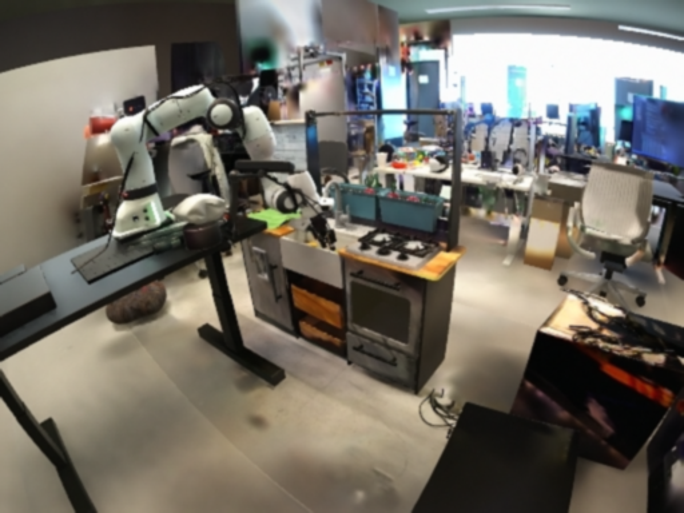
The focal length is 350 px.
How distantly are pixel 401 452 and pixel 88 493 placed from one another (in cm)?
119.5

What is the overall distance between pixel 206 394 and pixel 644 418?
5.557 feet

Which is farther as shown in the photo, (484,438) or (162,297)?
(162,297)

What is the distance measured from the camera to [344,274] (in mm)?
1360

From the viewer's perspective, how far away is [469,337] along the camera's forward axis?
1673 millimetres

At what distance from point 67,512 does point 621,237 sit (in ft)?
9.039

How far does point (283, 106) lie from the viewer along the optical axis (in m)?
2.752

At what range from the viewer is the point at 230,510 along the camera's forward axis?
90.1 centimetres

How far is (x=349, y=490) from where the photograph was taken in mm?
980

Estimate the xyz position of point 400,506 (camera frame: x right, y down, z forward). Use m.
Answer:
(0.183, 0.790, 0.909)

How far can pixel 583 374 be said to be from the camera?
33.76 inches

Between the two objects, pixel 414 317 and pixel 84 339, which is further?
pixel 84 339

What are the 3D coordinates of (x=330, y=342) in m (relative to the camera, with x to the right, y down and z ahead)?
(-0.052, 0.397, 1.594)

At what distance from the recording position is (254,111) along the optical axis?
1085 mm

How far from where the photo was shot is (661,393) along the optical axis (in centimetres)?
68.7

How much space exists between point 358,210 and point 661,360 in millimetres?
1278
